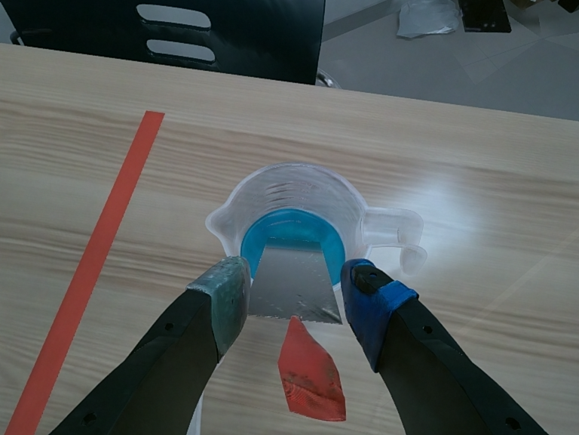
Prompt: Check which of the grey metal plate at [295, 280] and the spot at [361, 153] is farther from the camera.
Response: As for the grey metal plate at [295, 280] and the spot at [361, 153], the farther away is the spot at [361, 153].

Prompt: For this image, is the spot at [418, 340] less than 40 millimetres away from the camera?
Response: no

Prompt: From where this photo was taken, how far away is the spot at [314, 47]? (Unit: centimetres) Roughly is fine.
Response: The spot at [314, 47] sits 47 centimetres from the camera.

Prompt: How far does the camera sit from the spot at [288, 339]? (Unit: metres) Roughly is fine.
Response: The range from the camera to the spot at [288, 339] is 0.14 metres.

